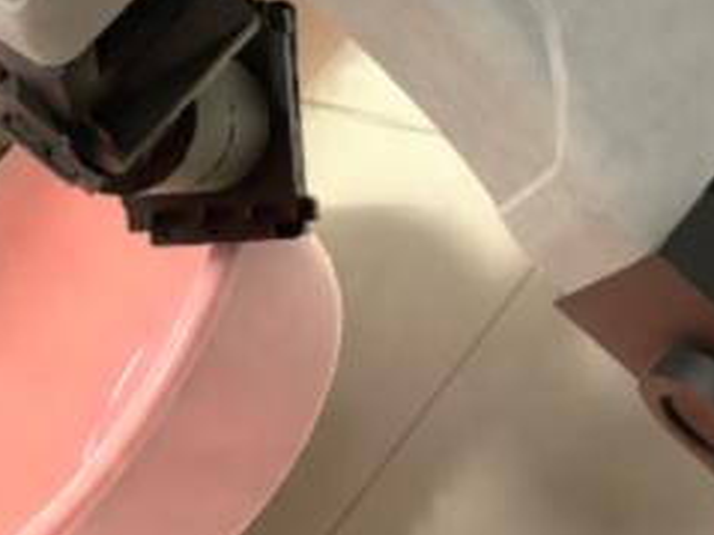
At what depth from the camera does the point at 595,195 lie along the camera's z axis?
285 mm

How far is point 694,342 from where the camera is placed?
0.981ft

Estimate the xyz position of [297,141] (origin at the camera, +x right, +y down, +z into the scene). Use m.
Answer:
(-0.025, -0.052, 0.700)

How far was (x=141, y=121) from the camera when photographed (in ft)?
1.733

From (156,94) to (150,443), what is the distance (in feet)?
0.741

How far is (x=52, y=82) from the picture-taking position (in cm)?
49.9

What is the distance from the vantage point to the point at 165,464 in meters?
0.727

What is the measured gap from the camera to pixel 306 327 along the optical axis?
2.564ft

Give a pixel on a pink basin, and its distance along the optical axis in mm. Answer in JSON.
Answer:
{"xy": [82, 390], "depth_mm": 951}

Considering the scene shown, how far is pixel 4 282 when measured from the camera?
94.6 centimetres

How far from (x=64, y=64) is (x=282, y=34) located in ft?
0.667

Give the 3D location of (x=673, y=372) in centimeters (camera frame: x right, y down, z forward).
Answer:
(5.7, 1.9, 29.9)

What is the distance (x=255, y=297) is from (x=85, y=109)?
0.778 feet

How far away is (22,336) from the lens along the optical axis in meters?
0.947

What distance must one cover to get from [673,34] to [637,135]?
0.020m
